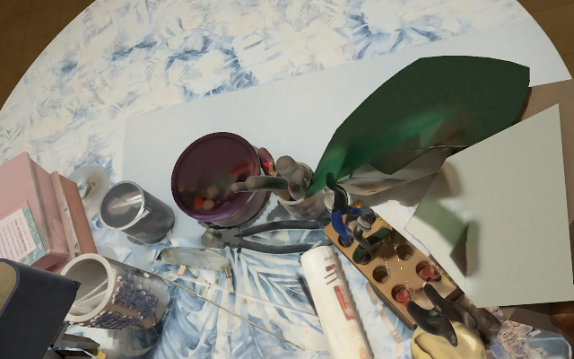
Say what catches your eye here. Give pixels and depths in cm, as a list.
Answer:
- pink storage box (13, 172): 78.3 cm
- black handled pliers (226, 237): 75.2 cm
- grey cup (133, 214): 80.9 cm
- white bottle (346, 320): 62.0 cm

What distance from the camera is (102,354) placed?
0.57m

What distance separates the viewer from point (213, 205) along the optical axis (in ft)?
2.31

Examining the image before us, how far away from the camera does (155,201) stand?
754 mm

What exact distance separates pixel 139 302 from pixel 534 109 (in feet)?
1.95

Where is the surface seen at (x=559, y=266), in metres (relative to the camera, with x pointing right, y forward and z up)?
(0.285, 0.482, -0.090)

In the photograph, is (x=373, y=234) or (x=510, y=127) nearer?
(x=510, y=127)

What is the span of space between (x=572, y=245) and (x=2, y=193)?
0.84 m

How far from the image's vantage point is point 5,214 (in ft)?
2.47

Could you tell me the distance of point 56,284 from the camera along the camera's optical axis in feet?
1.55

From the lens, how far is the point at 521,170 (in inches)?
20.36

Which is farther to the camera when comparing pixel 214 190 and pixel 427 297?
pixel 214 190

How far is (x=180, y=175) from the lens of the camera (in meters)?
0.74

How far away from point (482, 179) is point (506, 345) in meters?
0.24

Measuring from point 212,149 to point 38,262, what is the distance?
12.92 inches

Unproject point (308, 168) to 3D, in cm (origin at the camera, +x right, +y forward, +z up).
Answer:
(3.1, 67.3, 1.6)

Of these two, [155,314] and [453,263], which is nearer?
[453,263]

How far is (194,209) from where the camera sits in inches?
28.04
